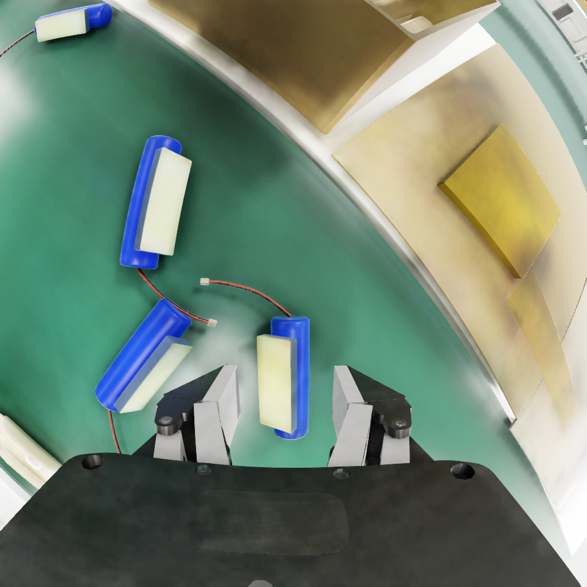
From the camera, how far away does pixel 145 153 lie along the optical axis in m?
0.12

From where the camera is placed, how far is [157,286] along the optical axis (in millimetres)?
139

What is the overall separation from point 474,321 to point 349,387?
0.406ft

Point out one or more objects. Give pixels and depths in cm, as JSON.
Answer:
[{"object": "cardboard mat", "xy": [445, 248], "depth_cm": 16.2}]

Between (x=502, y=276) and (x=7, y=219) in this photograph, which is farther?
(x=502, y=276)

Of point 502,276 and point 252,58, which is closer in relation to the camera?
point 252,58

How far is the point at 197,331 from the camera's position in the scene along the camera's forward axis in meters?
0.14

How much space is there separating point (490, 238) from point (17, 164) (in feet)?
1.05

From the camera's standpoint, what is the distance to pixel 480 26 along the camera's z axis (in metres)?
0.17

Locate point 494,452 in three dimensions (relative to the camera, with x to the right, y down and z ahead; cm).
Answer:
(20.7, 16.3, 21.3)

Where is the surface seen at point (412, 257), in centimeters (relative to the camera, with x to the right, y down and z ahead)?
(7.0, -2.1, 16.0)

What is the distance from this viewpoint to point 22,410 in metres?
0.12

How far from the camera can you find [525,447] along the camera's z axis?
212mm

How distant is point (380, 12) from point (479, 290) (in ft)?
0.57

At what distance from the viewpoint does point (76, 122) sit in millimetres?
119

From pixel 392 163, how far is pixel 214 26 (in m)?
0.13

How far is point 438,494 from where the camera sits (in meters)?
0.03

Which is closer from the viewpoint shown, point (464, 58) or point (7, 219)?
point (7, 219)
